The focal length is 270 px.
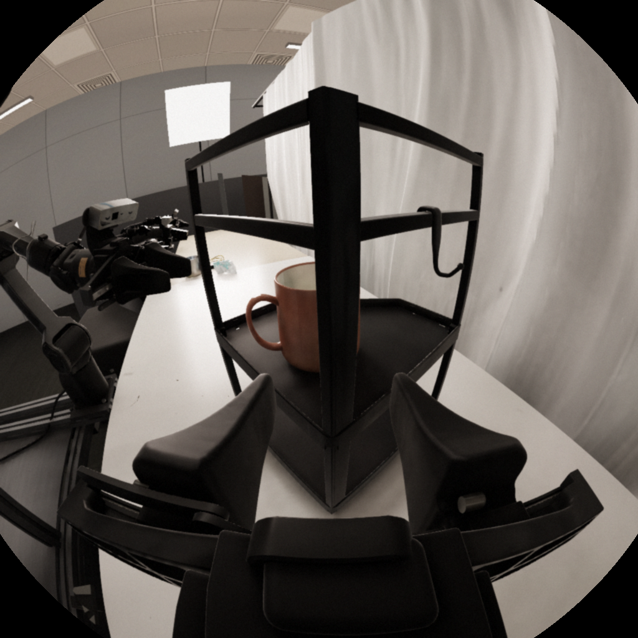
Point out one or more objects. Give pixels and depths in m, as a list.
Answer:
- black rack (354,436): 0.199 m

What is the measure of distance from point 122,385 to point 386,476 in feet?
1.837

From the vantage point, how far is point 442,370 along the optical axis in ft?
1.120

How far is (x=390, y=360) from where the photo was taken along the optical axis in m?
0.272

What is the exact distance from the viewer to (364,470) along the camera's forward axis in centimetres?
30.8

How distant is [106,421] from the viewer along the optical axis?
1.167 meters

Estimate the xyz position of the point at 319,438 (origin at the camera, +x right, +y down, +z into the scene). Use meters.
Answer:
(0.000, 0.092, 0.190)

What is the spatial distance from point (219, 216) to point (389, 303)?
0.264m

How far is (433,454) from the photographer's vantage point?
0.197ft

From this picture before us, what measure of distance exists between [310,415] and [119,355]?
4.436 ft

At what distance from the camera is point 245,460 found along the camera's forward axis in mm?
75

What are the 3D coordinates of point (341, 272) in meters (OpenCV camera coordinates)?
(0.011, -0.022, 0.123)

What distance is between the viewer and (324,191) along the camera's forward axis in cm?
10.1

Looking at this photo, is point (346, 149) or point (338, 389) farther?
point (338, 389)

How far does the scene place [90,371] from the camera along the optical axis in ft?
1.242

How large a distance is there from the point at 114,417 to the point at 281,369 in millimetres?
409

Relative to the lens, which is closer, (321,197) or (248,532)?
(248,532)

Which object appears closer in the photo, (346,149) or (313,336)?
(346,149)
